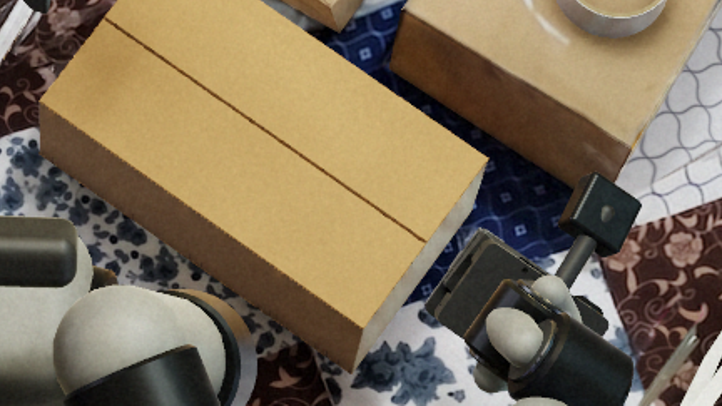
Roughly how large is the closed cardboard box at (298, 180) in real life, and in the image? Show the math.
Physical span ≈ 28.9 cm
Edge pixels: (90, 33), (427, 272)
Span in the image = √((427 − 90)² + (272 − 33)²) = 413 px
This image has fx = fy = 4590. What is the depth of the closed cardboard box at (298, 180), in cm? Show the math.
Distance from the camera = focal length × physical span / span in the image = 4590 × 28.9 / 413 = 321.2 cm
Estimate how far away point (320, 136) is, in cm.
320.4
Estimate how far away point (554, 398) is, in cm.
286.5
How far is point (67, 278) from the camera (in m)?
2.726
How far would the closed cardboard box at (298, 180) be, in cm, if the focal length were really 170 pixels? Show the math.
Distance from the camera = focal length × physical span / span in the image = 170 × 28.9 / 413 = 11.9 cm
